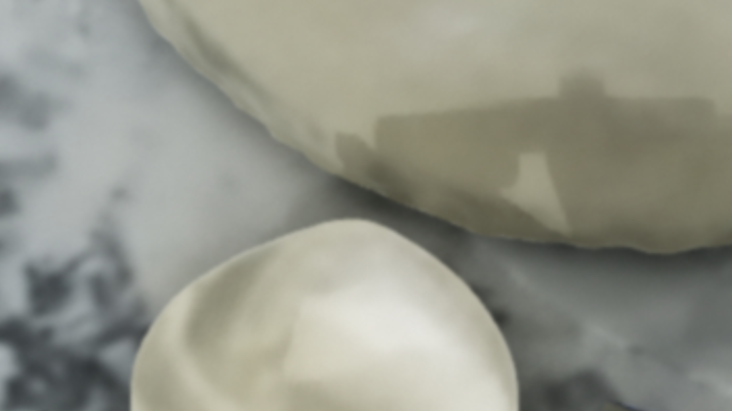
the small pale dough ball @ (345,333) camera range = 22.4 cm
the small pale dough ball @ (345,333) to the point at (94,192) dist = 7.2 cm
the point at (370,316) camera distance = 22.5 cm
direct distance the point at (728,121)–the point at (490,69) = 3.9 cm
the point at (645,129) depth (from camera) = 24.5 cm
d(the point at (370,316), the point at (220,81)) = 7.5 cm
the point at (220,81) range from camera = 28.3 cm
